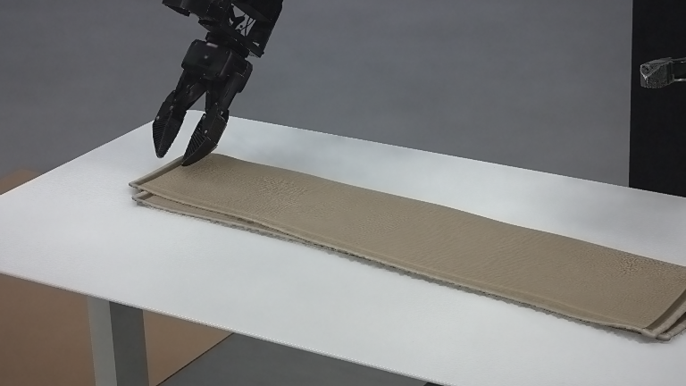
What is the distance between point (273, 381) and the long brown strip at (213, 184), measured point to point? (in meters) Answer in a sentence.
Measured in 3D, the distance from point (273, 381) to the long brown strip at (213, 184) is 1.22 meters.
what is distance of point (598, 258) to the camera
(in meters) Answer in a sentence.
Point (598, 258) appears at a camera distance of 2.11 meters.
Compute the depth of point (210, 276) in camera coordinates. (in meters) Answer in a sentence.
Looking through the camera, point (210, 276) is about 2.14 meters away.
